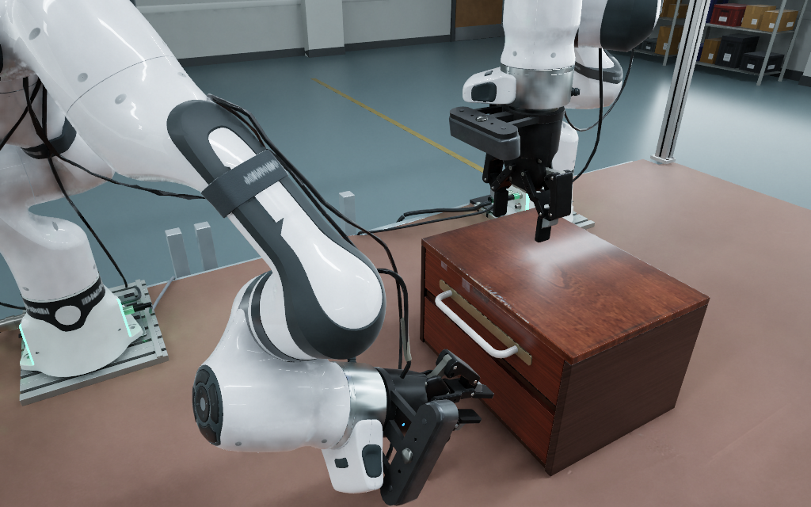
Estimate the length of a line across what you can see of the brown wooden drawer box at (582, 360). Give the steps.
Real size: about 43.8 cm
Opposite edges: (421, 274), (672, 409)
Apparent size = sqrt((672 - 421)^2 + (409 - 274)^2) = 285 px
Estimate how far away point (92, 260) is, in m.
0.89
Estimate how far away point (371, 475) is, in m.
0.55
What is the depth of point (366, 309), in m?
0.48
